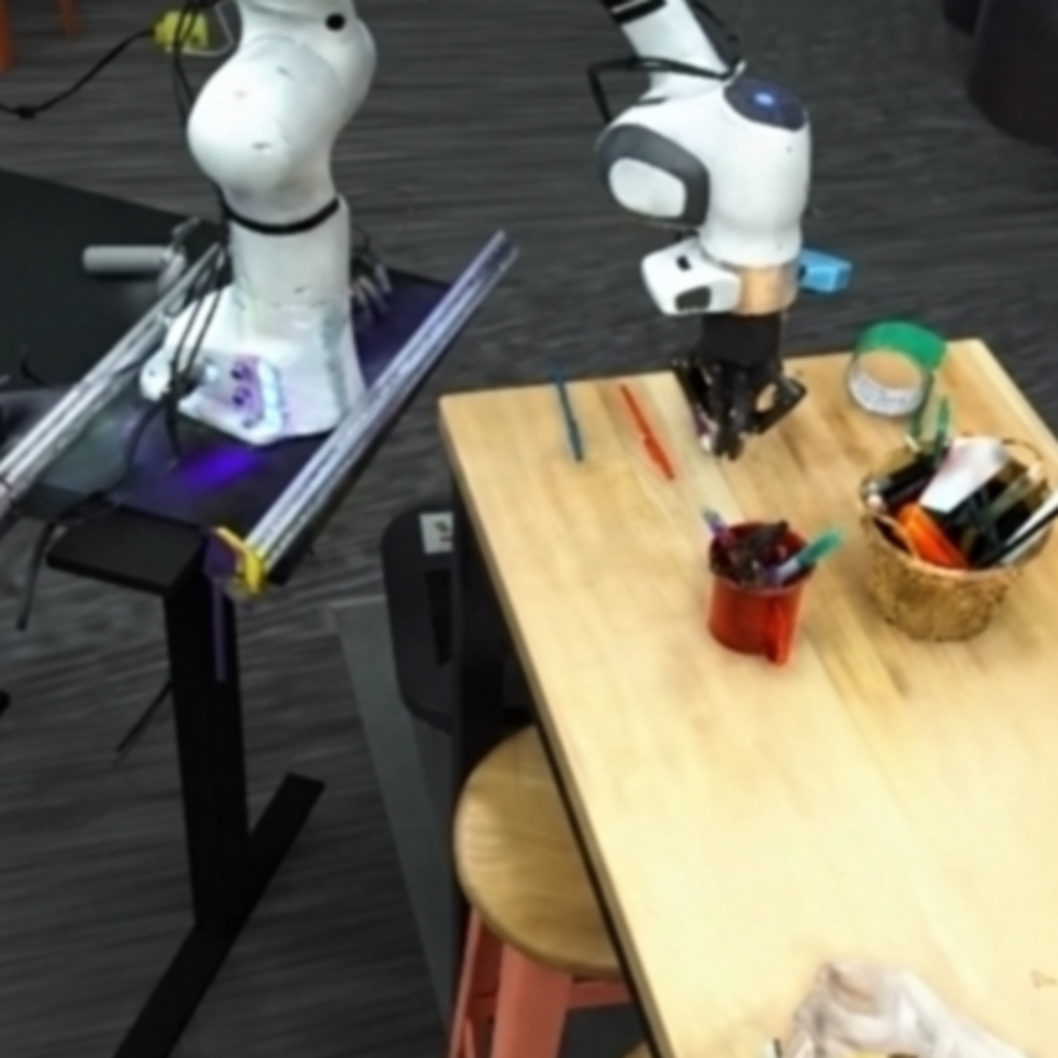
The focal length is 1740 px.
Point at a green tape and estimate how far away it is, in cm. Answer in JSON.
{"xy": [887, 403], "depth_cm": 178.8}
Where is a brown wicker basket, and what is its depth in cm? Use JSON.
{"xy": [942, 603], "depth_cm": 148.3}
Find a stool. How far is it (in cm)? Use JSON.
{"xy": [535, 963], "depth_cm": 164.3}
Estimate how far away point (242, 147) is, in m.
1.48
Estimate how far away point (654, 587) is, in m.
1.54
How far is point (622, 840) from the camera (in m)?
1.32
